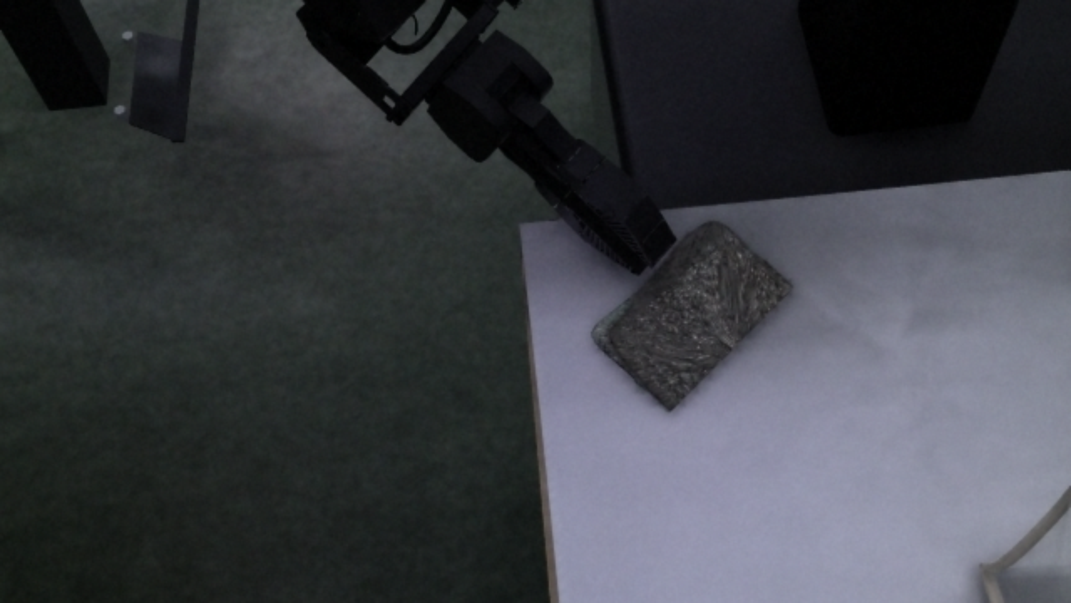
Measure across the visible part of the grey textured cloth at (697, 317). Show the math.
Real size ≈ 7.9 cm
Edges: (652, 273), (731, 350)
Size in the image = sqrt((731 - 652)^2 + (350 - 273)^2) = 110 px
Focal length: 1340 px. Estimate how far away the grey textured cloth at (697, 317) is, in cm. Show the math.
Distance from the camera = focal length * real size / size in the image = 1340 * 7.9 / 110 = 96.2 cm
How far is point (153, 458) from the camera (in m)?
1.580
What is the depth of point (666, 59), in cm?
142.1
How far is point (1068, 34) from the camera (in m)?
1.414
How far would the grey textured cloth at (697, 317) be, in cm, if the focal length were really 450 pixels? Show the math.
Distance from the camera = focal length * real size / size in the image = 450 * 7.9 / 110 = 32.3 cm
